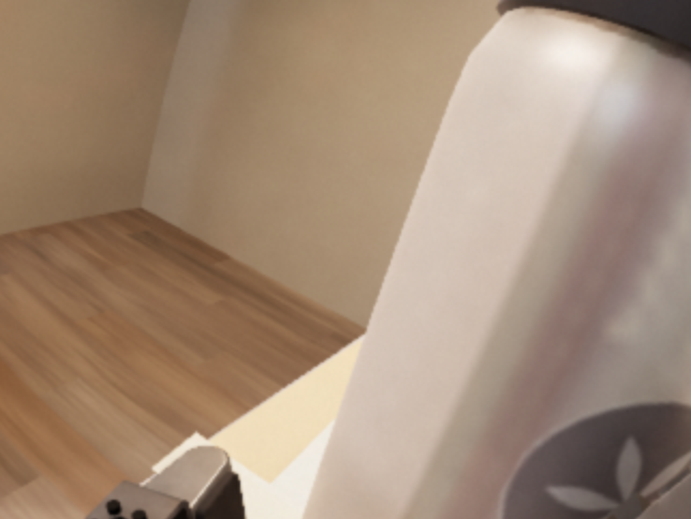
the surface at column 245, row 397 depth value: 190.0 centimeters
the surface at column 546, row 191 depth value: 7.5 centimeters
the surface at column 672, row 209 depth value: 6.5 centimeters
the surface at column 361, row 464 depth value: 10.6 centimeters
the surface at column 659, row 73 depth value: 6.5 centimeters
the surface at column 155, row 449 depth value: 153.6 centimeters
